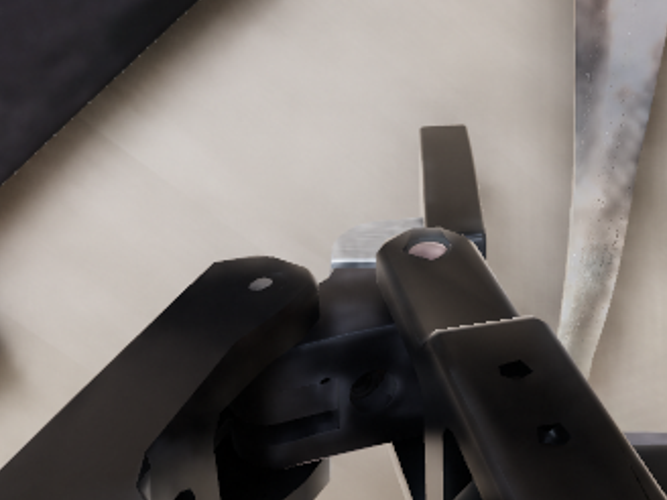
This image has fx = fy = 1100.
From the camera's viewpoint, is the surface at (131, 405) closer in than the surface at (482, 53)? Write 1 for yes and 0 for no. 1
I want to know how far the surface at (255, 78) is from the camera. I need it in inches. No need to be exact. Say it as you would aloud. Seven inches.
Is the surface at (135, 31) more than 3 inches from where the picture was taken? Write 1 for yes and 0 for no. 1
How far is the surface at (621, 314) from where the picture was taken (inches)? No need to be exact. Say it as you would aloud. Eight inches.
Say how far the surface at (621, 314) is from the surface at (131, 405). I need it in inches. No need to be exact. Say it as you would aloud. Five inches.
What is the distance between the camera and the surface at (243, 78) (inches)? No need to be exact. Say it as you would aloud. Seven inches.
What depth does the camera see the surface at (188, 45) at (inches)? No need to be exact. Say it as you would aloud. Seven inches.
